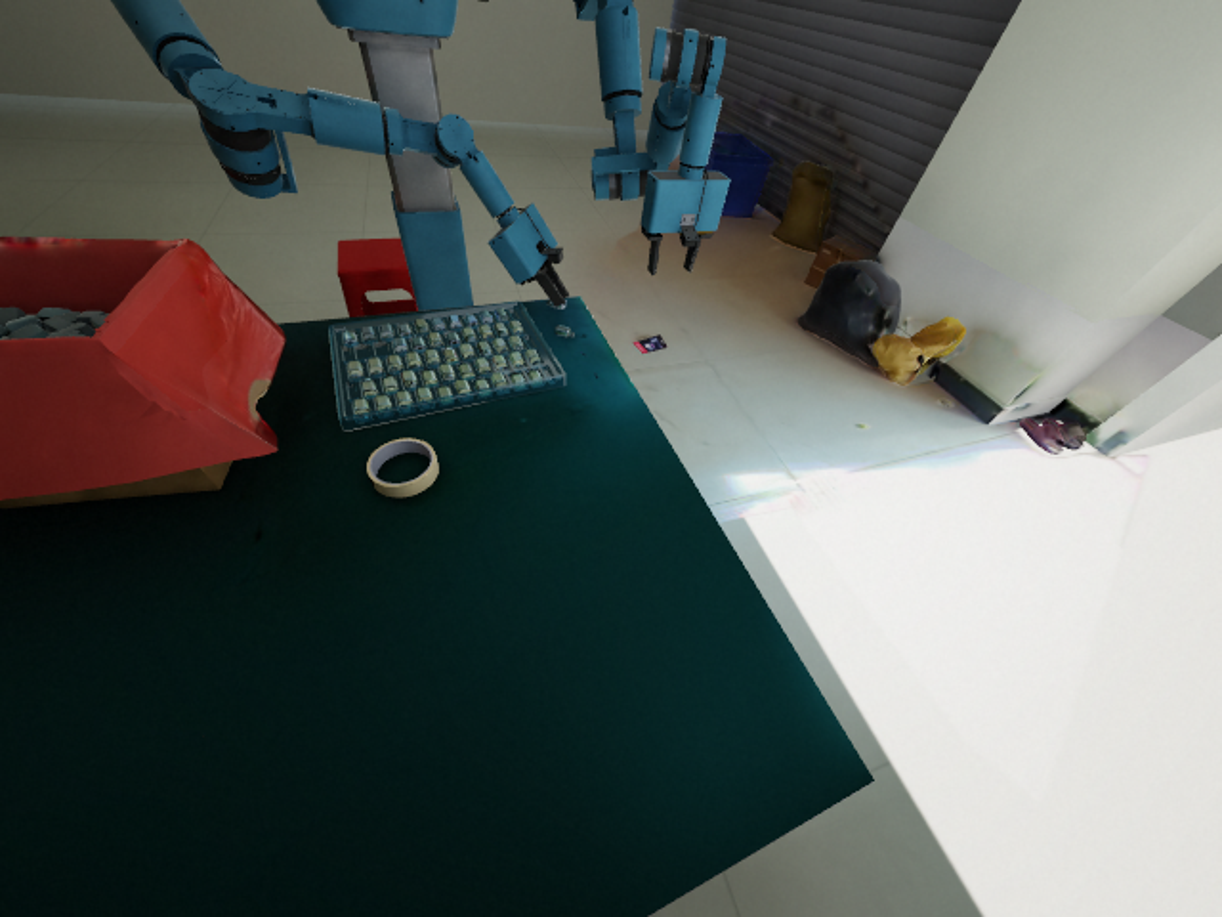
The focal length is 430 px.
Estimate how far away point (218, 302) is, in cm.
55.0
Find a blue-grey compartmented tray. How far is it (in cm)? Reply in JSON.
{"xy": [348, 396], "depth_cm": 68.7}
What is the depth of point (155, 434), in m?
0.454
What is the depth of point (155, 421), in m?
0.447
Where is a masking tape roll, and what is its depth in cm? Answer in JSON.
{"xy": [409, 490], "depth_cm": 57.8}
